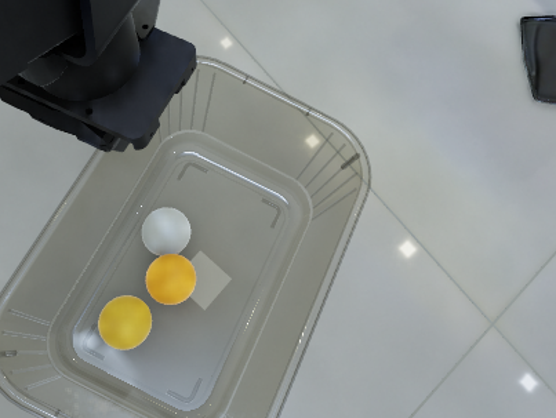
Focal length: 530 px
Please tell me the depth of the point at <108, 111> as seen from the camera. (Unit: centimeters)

26.1 cm

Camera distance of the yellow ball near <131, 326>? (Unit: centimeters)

40.1 cm

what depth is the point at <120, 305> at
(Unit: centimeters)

40.6 cm

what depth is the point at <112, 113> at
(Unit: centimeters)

26.1 cm

